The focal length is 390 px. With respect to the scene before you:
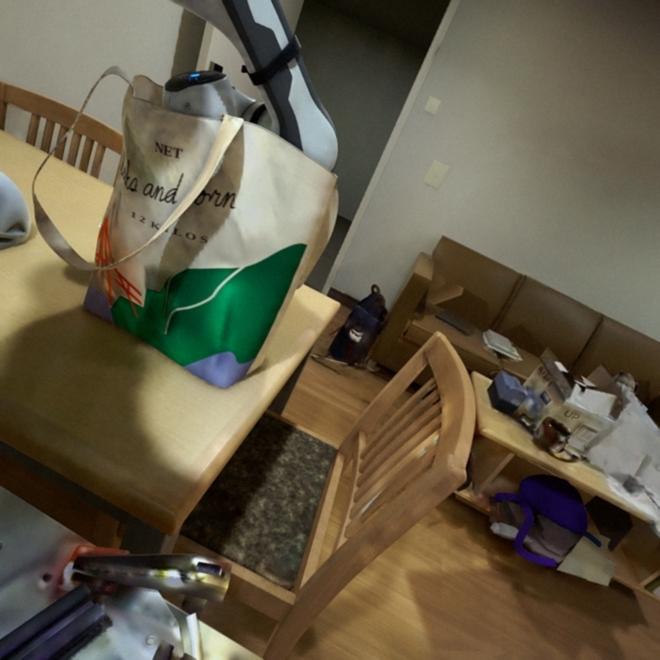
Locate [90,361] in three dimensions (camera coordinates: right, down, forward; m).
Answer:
(-0.332, 0.044, 0.534)

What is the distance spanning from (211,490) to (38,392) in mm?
445

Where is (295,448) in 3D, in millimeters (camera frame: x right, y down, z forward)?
(-89, 308, 1000)

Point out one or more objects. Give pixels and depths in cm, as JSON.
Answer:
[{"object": "wooden chair", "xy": [261, 513], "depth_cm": 81.0}, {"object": "cloth tote bag", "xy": [208, 184], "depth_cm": 45.2}]

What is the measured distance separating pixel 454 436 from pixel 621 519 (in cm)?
168.6

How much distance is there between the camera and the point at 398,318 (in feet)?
7.464

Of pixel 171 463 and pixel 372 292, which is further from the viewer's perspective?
pixel 372 292

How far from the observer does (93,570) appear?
25.5 centimetres

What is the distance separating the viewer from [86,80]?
1.523 metres

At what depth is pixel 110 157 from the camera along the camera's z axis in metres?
1.821

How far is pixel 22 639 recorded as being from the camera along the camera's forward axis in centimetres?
20.7

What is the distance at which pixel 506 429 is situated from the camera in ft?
5.082

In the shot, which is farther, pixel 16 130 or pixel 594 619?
pixel 594 619

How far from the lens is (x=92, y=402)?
1.577 ft

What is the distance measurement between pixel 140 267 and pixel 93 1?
153.7cm

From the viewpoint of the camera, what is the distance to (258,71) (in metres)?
0.403

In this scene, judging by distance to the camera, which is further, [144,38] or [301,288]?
[144,38]

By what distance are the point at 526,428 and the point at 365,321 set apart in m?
1.017
